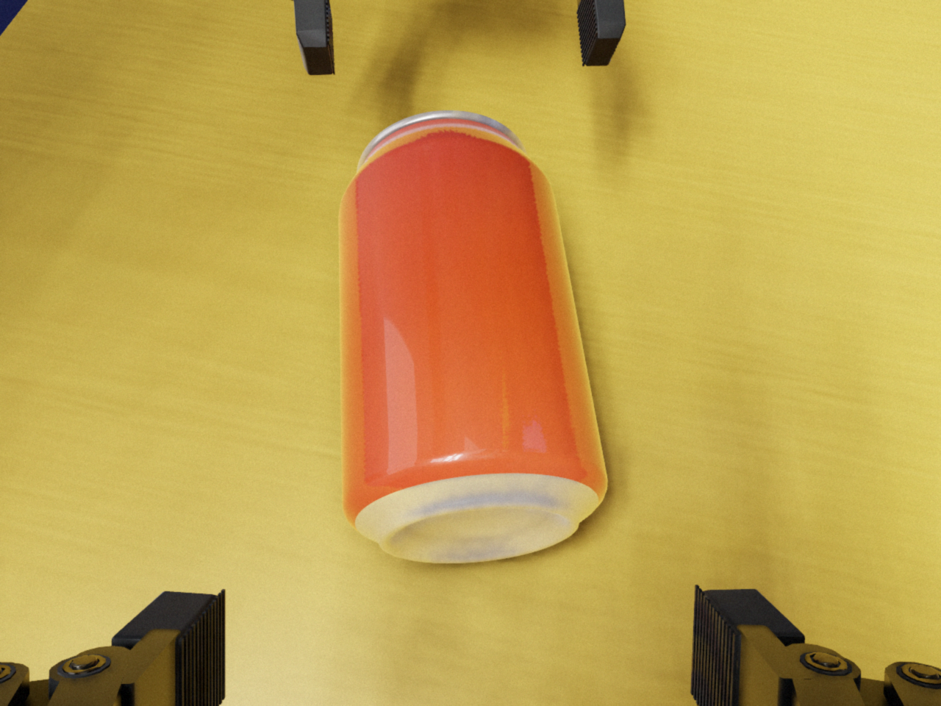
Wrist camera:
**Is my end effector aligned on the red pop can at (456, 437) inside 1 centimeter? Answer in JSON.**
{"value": false}

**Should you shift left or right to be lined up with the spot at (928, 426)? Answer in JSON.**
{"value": "right"}

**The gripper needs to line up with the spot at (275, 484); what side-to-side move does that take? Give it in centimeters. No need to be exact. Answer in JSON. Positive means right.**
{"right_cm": -6}

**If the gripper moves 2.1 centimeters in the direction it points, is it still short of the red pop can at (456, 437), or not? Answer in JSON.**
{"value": true}

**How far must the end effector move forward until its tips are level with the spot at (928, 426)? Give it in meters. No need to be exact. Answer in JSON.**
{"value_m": 0.12}

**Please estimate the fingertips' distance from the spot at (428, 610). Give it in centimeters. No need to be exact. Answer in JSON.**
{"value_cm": 9}

